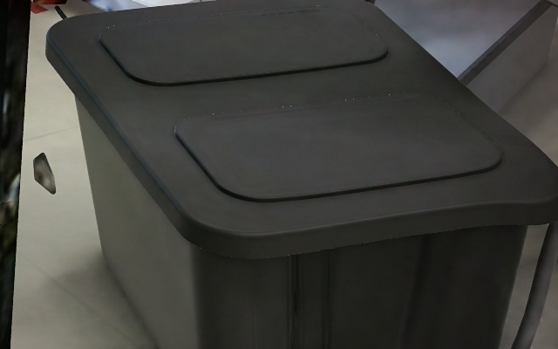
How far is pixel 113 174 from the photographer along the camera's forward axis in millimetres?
2425

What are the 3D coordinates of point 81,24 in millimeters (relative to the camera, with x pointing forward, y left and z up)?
(2528, 233, 176)

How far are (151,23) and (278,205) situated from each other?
1.473 ft

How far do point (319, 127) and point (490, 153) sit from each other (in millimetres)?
186

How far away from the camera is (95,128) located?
2.456 meters

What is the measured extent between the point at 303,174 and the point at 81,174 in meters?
0.652

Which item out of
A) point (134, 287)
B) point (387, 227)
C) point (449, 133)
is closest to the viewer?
point (387, 227)

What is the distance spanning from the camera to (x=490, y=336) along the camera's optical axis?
233.1 cm

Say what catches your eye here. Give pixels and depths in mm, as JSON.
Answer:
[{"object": "storage box lid", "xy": [339, 140], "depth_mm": 2288}]

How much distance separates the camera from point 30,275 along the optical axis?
256.5 centimetres

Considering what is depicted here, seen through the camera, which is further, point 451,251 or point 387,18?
point 387,18

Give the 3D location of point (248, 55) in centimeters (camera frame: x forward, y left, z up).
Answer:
(247.2, 3.5, 13.7)

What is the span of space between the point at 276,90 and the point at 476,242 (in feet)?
1.029

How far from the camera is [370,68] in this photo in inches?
97.41

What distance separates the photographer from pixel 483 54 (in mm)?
2884

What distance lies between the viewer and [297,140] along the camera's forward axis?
2.283m

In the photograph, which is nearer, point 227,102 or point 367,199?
point 367,199

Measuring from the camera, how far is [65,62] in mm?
2434
